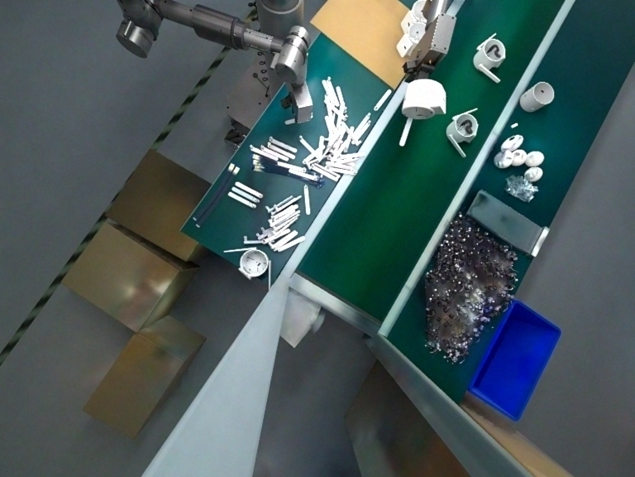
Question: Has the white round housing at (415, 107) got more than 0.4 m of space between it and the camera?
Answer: Yep

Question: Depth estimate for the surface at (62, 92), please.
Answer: 1.473 m

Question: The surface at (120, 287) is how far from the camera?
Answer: 1.142 m

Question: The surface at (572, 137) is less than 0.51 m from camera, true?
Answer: Nope

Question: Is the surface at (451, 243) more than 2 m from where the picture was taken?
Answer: Nope

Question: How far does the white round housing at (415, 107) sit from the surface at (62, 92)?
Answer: 2.129 m

